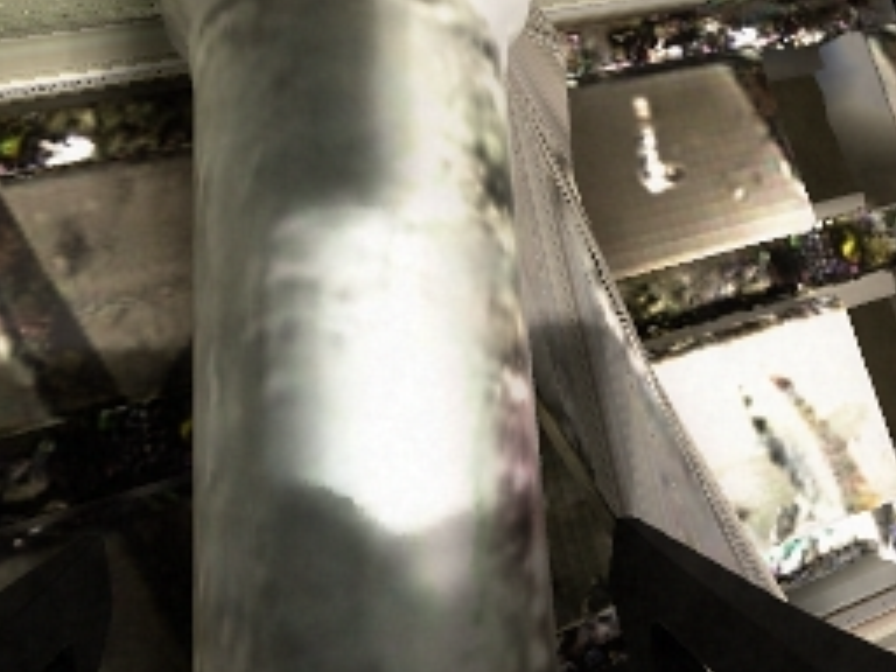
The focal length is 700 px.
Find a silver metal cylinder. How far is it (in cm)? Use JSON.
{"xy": [386, 586], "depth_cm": 7.8}
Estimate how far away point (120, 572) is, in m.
0.119
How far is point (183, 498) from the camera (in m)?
0.123
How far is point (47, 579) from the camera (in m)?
0.087
